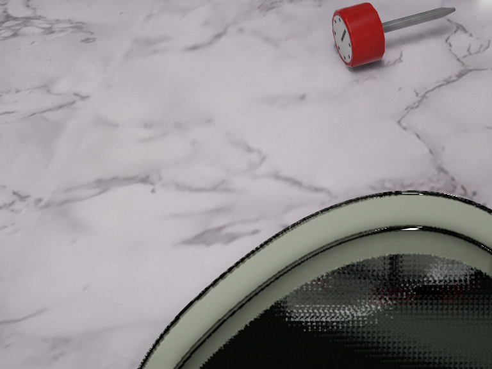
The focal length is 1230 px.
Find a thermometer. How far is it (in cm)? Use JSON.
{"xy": [364, 27], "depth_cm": 62.1}
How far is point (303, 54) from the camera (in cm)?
65.3
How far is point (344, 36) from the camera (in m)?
0.628
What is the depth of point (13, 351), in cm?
51.3
